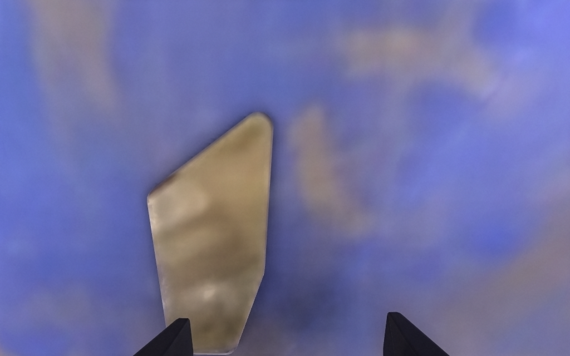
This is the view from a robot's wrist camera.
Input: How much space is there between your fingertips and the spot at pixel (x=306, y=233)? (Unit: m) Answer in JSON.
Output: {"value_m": 0.029}
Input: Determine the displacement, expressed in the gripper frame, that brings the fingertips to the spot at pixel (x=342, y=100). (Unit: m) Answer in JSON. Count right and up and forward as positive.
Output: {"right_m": 0.014, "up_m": 0.056, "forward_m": 0.024}
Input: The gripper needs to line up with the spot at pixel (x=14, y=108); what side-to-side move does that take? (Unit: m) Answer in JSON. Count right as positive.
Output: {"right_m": -0.074}
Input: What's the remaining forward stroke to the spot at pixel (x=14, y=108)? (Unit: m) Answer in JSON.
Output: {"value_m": 0.024}
